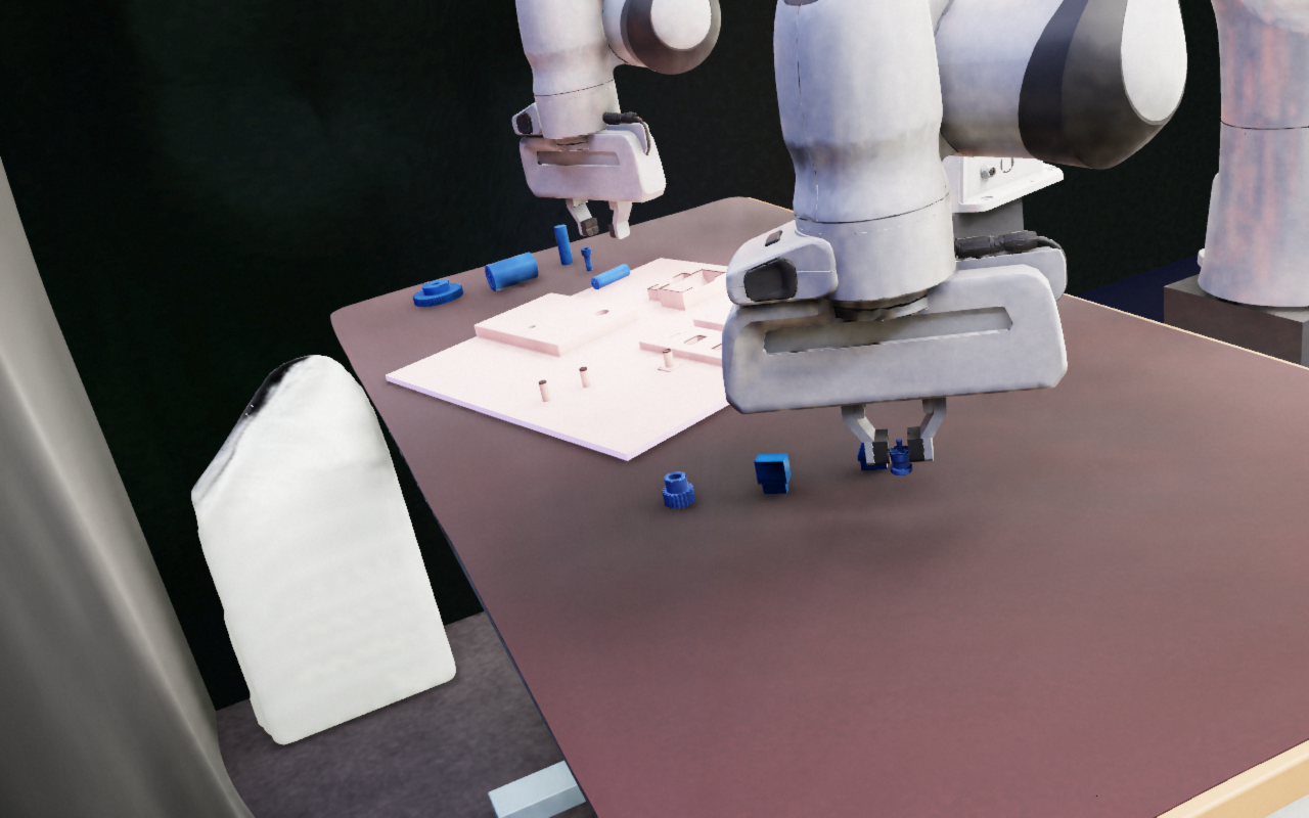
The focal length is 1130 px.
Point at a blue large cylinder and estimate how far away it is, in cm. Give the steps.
Pixel: (514, 265)
Opposite edges: (486, 279), (536, 263)
Size in pixels = √((536 − 486)² + (279 − 263)²) = 52 px
Real size ≈ 6.4 cm
Distance = focal length × real size ÷ size in pixels = 1130 × 6.4 ÷ 52 = 139.1 cm
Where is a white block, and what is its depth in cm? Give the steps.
Pixel: (352, 573)
Opposite edges: (260, 386), (362, 714)
Size in pixels = √((362 − 260)² + (714 − 386)²) = 343 px
Real size ≈ 63.1 cm
Distance = focal length × real size ÷ size in pixels = 1130 × 63.1 ÷ 343 = 207.9 cm
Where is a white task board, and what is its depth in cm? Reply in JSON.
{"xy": [662, 329], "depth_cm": 109.7}
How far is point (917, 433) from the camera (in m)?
0.70
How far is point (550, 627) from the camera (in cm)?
68.2
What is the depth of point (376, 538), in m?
2.02
